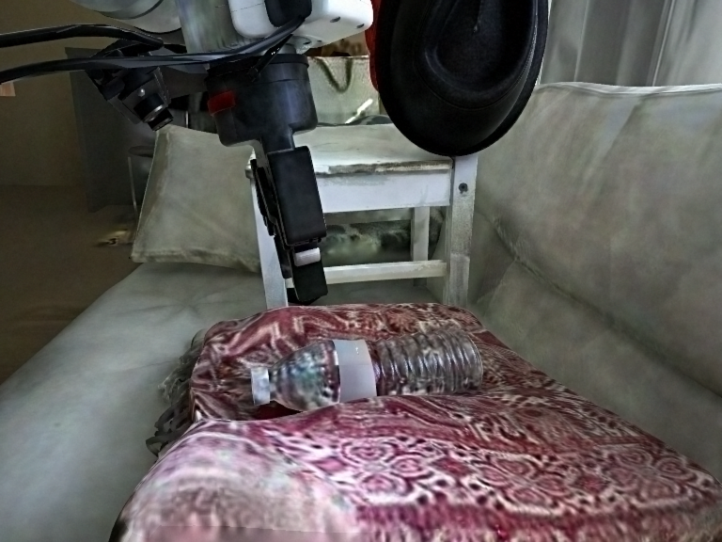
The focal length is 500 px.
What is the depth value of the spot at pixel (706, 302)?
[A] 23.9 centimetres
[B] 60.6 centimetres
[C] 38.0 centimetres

C

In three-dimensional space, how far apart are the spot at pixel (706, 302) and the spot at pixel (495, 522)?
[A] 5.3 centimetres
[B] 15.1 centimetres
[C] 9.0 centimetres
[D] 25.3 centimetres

D

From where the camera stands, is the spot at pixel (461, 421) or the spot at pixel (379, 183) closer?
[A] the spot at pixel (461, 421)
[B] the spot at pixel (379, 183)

A

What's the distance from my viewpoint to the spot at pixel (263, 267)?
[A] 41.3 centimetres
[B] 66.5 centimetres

B

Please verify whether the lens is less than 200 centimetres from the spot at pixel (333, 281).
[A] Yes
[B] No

A

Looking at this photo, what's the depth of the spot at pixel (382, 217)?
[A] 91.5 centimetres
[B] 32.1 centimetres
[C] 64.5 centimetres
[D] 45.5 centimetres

A

